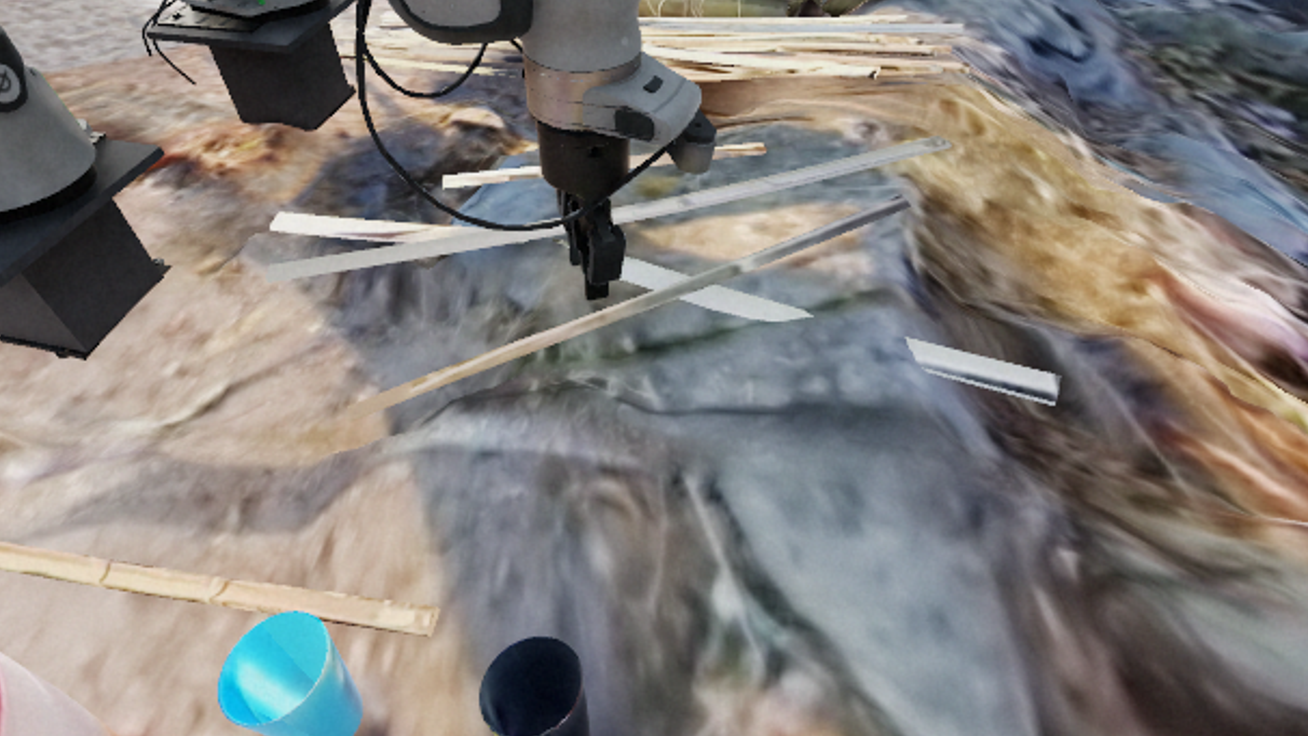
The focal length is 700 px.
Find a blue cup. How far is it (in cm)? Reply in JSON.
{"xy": [318, 689], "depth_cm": 46.3}
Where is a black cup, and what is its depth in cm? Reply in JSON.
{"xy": [529, 711], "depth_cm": 51.9}
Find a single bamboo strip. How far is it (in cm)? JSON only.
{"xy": [639, 208], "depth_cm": 85.4}
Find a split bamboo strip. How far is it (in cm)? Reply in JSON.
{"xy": [249, 598], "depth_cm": 60.1}
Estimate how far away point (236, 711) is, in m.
0.469
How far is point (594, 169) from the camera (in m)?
0.545
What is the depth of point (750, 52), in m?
1.202
